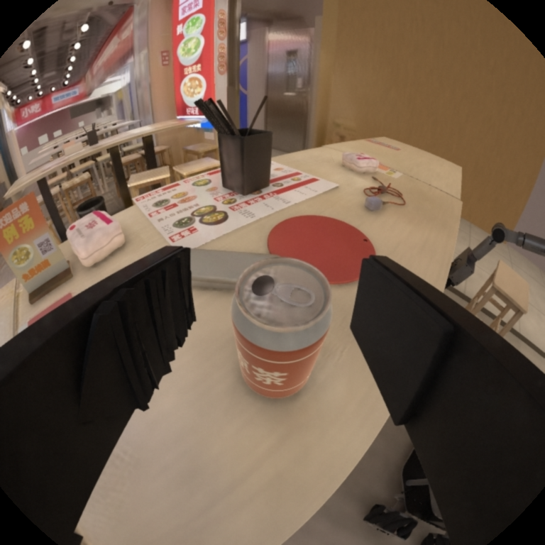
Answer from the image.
How far does the pink white tissue pack located at (86, 245) sit from the spot at (69, 340)? (in cm) approx. 37.5 cm
How far is the paper menu mat located at (185, 213) beyond the spot at (39, 252) as seen from the camera? (in cm) approx. 18.6 cm
How far apart are the paper menu mat located at (185, 213) and the spot at (218, 465) in real space, point to point? (in cm) approx. 41.4 cm
